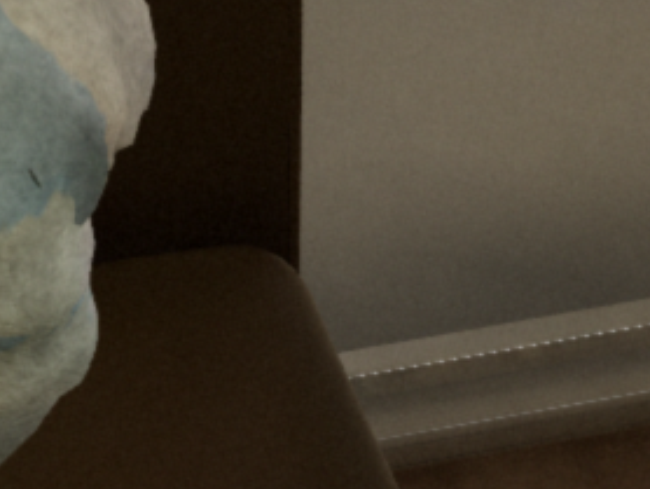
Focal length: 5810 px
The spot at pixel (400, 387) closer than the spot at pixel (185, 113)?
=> No.
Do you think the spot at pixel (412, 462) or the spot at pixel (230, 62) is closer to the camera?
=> The spot at pixel (230, 62).
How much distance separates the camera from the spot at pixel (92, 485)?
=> 1.8 m.
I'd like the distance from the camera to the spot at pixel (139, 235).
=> 1.9 m.
